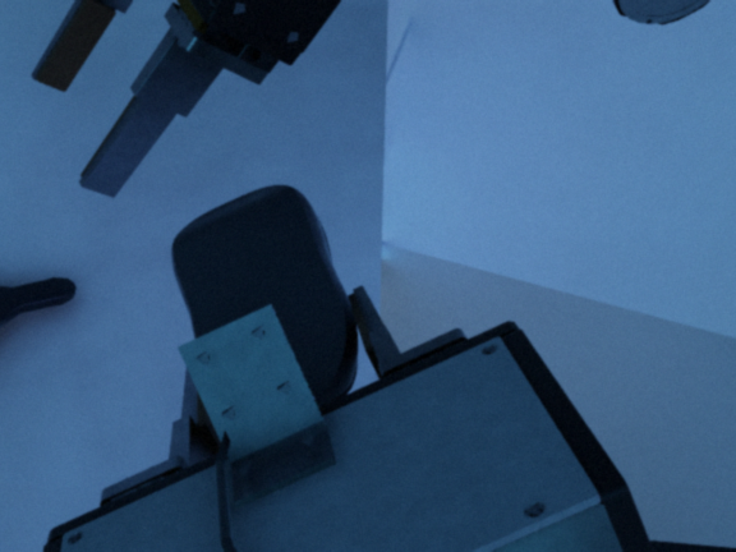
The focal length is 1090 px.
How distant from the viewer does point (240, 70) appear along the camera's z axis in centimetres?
41.2

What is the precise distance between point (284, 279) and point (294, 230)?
0.021 meters

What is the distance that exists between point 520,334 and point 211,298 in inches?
5.48

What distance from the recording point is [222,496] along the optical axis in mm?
259

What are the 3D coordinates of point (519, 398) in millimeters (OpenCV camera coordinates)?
(36, 29, 263)

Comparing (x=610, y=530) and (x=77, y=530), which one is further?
(x=77, y=530)

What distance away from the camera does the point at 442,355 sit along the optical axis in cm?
29.5

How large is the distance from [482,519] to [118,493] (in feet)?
0.406

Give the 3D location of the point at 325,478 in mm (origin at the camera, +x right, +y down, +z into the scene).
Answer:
(-10, 49, 266)

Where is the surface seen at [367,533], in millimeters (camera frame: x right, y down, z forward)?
(0, 57, 241)

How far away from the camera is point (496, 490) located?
0.236m

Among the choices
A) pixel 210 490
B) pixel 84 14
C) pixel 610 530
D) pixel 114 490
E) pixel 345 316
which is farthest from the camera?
pixel 84 14

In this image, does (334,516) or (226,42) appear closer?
(334,516)

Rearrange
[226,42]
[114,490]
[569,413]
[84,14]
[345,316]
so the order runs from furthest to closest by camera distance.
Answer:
[84,14] > [226,42] > [345,316] > [114,490] > [569,413]

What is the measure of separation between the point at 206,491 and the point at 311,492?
3.5cm

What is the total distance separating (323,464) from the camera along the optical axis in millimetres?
269

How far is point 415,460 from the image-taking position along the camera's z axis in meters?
0.257

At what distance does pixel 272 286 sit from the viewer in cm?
38.4

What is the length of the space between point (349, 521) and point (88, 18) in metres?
0.316

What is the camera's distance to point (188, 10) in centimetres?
40.2

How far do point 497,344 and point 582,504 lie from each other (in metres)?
0.073

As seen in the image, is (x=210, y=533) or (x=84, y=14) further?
(x=84, y=14)

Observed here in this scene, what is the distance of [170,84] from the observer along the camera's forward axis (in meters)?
0.426
